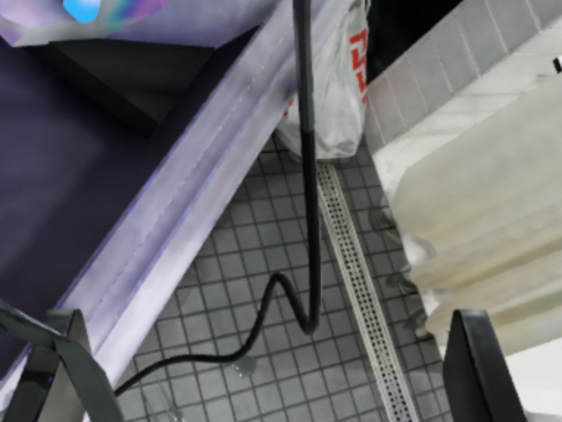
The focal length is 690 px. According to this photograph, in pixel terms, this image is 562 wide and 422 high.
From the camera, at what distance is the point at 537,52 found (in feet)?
4.234

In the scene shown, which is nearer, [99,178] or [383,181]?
[99,178]

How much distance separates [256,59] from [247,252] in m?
1.094

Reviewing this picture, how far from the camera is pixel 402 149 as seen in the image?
162.4 centimetres

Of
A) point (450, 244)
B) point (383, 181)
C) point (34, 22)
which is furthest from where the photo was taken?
point (383, 181)

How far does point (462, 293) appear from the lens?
1.444m

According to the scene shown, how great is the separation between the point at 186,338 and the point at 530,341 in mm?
648

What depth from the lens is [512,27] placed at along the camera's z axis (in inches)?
49.26

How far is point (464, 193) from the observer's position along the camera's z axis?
132.7 centimetres

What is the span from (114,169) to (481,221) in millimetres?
1225

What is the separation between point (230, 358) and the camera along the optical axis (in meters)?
0.516

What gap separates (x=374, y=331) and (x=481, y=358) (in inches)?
51.73

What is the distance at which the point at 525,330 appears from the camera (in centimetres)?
133.7

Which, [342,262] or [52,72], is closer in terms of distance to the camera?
[52,72]

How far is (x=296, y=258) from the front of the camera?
54.91 inches

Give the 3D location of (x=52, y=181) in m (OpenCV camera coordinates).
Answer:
(-0.080, -0.010, 0.241)

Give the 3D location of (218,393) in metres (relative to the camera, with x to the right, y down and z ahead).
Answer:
(-0.109, 0.320, 1.209)

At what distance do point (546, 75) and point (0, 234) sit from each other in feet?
4.567

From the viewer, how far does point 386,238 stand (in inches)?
60.21

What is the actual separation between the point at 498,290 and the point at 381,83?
548 mm

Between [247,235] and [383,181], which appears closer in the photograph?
[247,235]

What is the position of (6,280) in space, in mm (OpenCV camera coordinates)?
(-88, 22, 221)

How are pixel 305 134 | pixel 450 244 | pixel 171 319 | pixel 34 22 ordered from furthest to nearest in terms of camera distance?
pixel 450 244, pixel 171 319, pixel 305 134, pixel 34 22
